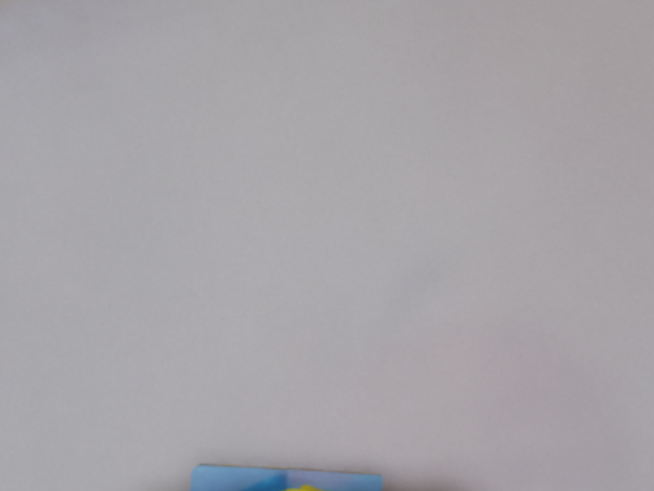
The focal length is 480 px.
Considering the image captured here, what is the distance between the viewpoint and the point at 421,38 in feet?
0.58

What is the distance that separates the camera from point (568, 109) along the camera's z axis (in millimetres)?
176

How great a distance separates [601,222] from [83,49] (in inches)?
7.00

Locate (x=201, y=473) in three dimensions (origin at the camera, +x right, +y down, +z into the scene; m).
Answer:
(-0.039, 0.070, 0.134)

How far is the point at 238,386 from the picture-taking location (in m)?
0.14

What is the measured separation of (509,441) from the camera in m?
0.15

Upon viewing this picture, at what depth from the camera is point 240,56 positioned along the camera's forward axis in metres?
0.17

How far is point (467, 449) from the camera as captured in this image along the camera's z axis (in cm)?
14.8

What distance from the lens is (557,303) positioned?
16.2cm

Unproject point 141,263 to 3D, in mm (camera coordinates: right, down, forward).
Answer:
(-61, 7, 148)

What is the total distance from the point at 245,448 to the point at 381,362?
0.05 metres

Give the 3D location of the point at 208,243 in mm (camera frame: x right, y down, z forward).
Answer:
(-40, 1, 152)

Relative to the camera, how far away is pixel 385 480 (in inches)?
5.63

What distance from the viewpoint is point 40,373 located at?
0.446 feet

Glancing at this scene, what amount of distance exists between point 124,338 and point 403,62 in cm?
12.8

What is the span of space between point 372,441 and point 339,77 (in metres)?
0.12

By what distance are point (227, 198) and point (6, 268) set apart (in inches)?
2.91
